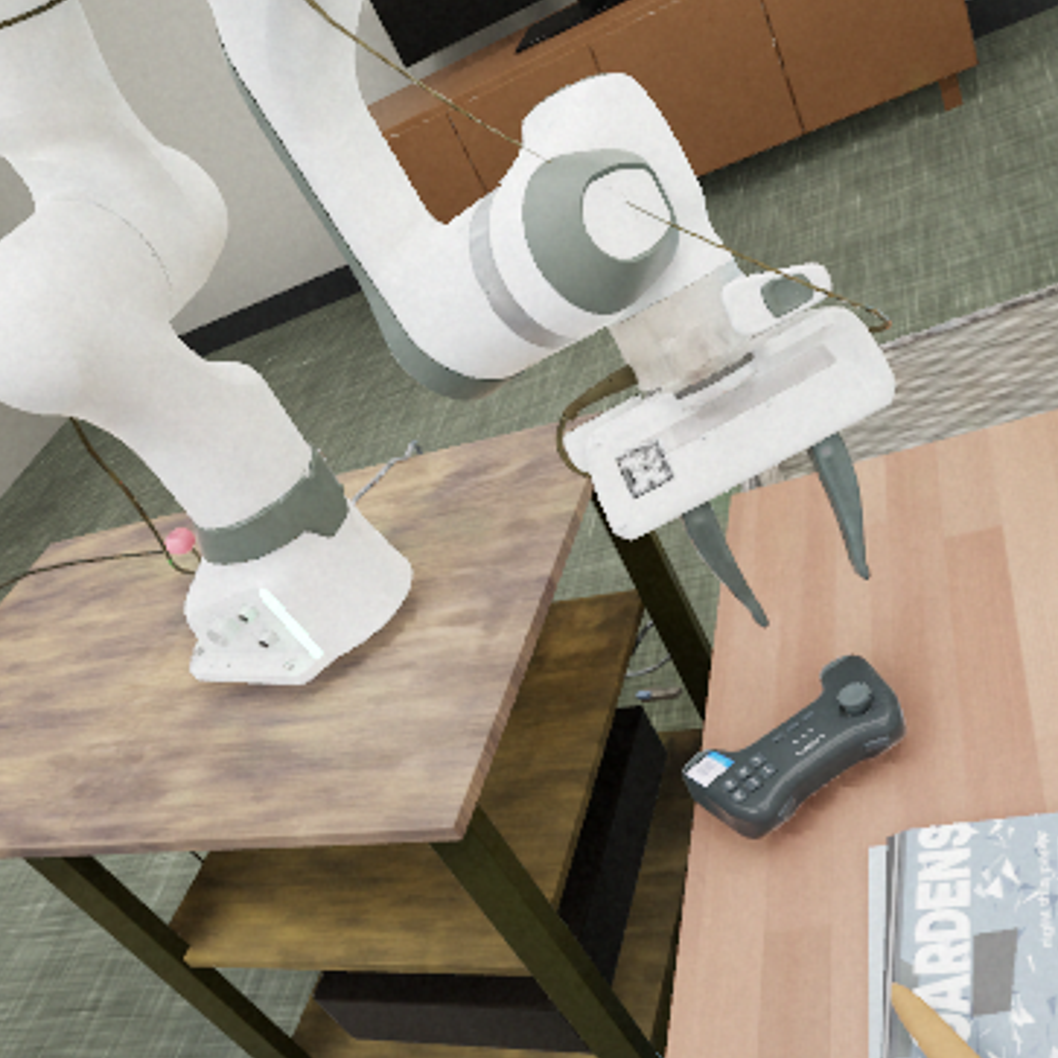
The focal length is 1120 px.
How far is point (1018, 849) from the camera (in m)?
0.673
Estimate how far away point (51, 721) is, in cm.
111.1
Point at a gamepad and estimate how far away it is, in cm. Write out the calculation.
Position in the image: (767, 785)
Edge pixels: (708, 810), (888, 686)
Size in pixels = √((888 − 708)² + (810 − 686)²) = 219 px
Physical size ≈ 14.9 cm
Distance from the camera = focal length × physical size ÷ size in pixels = 1120 × 14.9 ÷ 219 = 76.2 cm
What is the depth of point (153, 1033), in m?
1.629
